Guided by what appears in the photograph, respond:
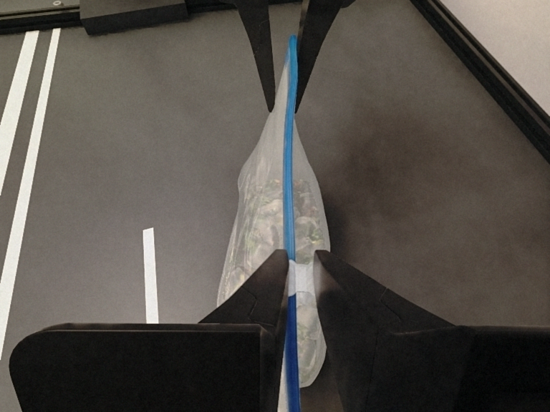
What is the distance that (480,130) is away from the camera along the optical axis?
1.169 ft

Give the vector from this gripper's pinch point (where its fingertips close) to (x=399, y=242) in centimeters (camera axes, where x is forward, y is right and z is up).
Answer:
(17.3, 10.4, -1.3)

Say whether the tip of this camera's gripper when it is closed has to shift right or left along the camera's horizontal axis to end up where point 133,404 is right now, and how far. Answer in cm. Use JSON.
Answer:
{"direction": "left", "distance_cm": 2.5}

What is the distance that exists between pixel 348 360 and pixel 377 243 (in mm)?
222

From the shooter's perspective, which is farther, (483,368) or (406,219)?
(406,219)

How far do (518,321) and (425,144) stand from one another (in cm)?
18.6

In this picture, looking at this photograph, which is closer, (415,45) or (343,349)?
(343,349)

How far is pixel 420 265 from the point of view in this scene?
10.76 inches

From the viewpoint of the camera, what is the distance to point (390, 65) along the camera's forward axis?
41.5 cm

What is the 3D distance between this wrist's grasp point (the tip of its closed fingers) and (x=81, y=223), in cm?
25.8

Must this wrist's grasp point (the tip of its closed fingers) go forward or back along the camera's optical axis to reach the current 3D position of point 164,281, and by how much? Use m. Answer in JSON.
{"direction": "forward", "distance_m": 0.153}

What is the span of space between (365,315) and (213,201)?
254 millimetres

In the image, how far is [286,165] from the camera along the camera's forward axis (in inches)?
5.28

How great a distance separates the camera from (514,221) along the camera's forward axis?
29.7 cm

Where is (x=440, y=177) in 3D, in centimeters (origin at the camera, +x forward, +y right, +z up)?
(32.2, 16.8, 3.0)

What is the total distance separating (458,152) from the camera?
0.339m

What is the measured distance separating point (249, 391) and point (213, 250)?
9.71 inches

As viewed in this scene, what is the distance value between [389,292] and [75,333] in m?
0.063

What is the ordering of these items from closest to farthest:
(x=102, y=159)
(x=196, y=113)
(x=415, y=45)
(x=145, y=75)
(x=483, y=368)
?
(x=483, y=368) < (x=102, y=159) < (x=196, y=113) < (x=145, y=75) < (x=415, y=45)

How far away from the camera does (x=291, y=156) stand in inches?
5.40

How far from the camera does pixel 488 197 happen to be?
0.310 m

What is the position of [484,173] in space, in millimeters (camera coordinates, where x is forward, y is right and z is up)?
(325, 215, 33)

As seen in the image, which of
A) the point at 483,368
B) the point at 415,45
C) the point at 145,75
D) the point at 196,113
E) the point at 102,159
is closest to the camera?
the point at 483,368

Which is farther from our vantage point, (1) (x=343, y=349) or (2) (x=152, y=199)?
(2) (x=152, y=199)

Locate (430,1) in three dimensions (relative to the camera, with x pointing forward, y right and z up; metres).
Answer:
(0.459, 0.226, 0.297)

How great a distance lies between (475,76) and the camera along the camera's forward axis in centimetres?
40.1

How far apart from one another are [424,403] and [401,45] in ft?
1.609
